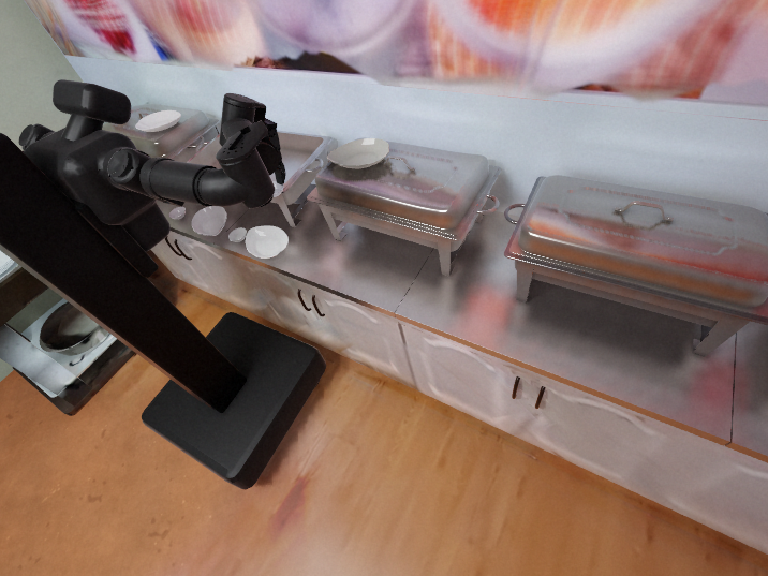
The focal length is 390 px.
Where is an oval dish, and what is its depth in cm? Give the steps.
Position in the image: (341, 154)
Opposite edges: (328, 153), (388, 153)
Size in pixels = 388 - 328 = 60 px
Physical size ≈ 19.3 cm
Depth = focal length * physical size / size in pixels = 390 * 19.3 / 60 = 125.5 cm
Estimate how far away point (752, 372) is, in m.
0.896
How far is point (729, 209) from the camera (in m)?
0.892
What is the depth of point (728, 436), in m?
0.825
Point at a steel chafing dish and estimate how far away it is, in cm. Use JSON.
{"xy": [444, 245], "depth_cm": 111.0}
